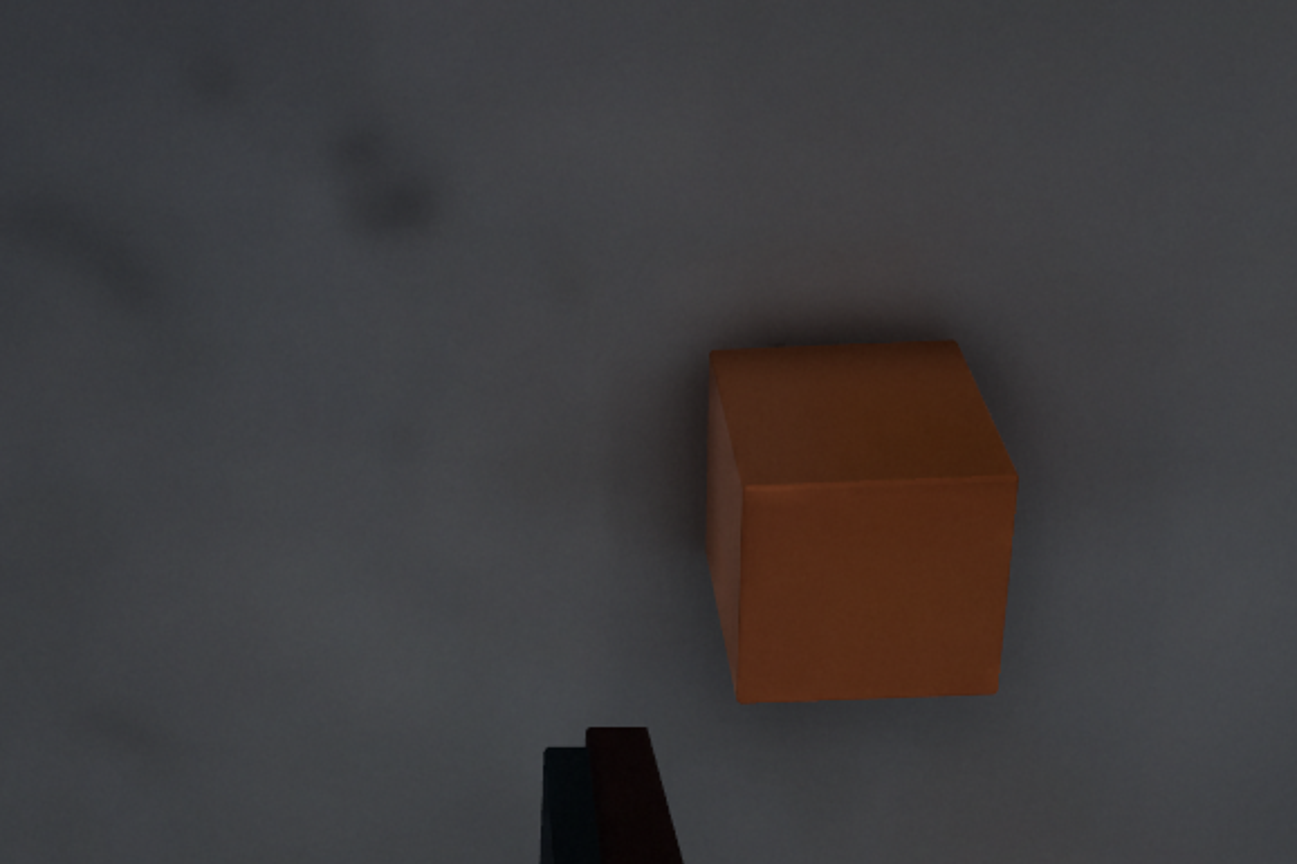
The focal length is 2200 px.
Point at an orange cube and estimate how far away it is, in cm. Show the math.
Location: (887, 454)
Edges: (855, 343), (868, 699)
Size in the image = sqrt((868 - 855)^2 + (699 - 343)^2) = 356 px
Real size: about 3.9 cm
Distance from the camera = focal length * real size / size in the image = 2200 * 3.9 / 356 = 24.1 cm
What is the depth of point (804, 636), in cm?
22.8
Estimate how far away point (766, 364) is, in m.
0.241
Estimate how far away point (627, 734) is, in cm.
15.3
